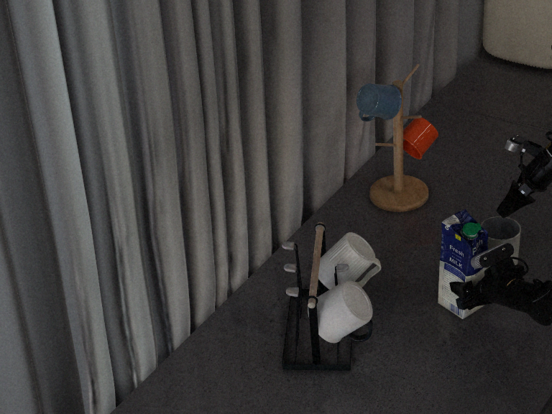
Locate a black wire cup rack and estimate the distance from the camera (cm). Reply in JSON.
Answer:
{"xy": [291, 267], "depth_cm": 240.1}

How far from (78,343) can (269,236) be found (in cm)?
56.5

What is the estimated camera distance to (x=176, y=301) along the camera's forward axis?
2423mm

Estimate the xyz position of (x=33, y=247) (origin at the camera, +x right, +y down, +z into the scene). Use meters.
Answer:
(-0.383, 0.064, 2.015)

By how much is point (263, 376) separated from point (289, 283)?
0.919 feet

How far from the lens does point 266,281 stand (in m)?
2.630

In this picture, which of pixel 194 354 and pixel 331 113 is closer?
pixel 194 354

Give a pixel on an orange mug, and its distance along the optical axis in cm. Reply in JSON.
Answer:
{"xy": [417, 137], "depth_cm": 276.6}

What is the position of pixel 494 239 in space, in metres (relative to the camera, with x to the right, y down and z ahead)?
(0.435, 0.065, 2.538)

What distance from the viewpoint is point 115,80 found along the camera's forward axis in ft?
6.673

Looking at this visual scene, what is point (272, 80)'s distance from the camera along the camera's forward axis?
99.44 inches

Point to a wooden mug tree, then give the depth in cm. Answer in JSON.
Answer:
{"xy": [395, 189], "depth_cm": 283.2}

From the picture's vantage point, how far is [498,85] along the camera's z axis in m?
3.212

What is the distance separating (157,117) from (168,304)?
418 millimetres

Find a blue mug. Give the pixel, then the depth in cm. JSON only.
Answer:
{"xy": [389, 96], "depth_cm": 264.3}

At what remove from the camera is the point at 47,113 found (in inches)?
76.84

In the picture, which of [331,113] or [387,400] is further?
[331,113]

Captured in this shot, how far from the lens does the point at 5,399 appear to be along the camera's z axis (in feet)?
6.879

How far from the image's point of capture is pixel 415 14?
9.795ft

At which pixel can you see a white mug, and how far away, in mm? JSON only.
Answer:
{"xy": [343, 310], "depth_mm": 2312}

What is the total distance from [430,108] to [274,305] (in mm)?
819

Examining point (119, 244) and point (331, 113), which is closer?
point (119, 244)
